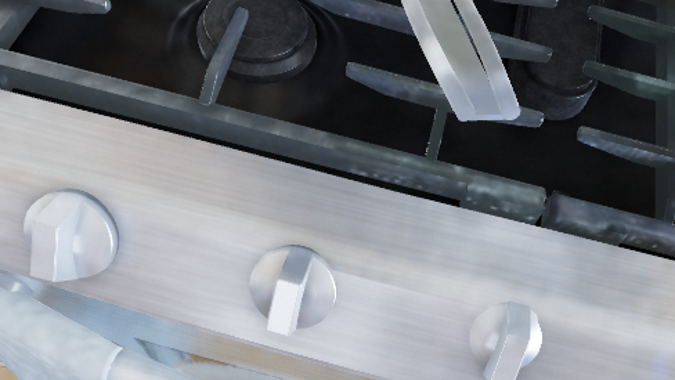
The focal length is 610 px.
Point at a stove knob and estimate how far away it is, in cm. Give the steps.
Location: (287, 300)
Edge pixels: (275, 248), (311, 326)
Apparent size = √((311 - 275)² + (326 - 248)²) = 86 px
Physical size ≈ 5.0 cm
Distance = focal length · physical size / apparent size = 610 · 5.0 / 86 = 35.5 cm
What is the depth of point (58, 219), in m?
0.319
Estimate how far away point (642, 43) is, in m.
0.530
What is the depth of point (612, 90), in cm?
49.7
